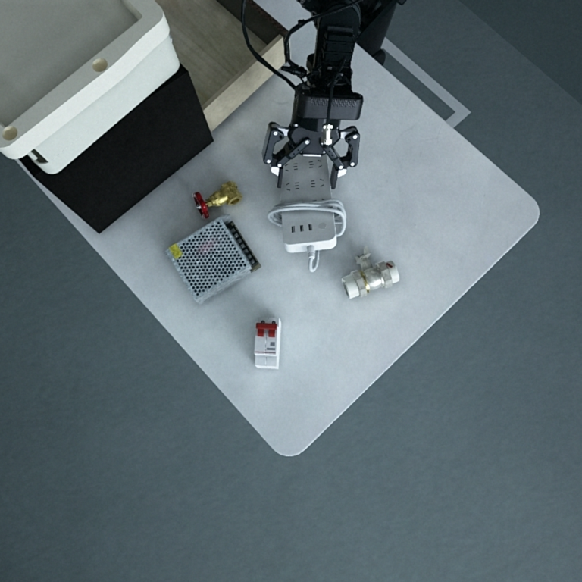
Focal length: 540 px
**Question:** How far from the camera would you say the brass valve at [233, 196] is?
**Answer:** 0.9 meters from the camera.

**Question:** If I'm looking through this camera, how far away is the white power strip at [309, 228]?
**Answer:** Approximately 0.9 meters.

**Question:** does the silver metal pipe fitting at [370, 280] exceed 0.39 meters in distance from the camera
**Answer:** Yes.

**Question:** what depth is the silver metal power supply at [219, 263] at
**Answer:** Estimated at 0.9 meters.

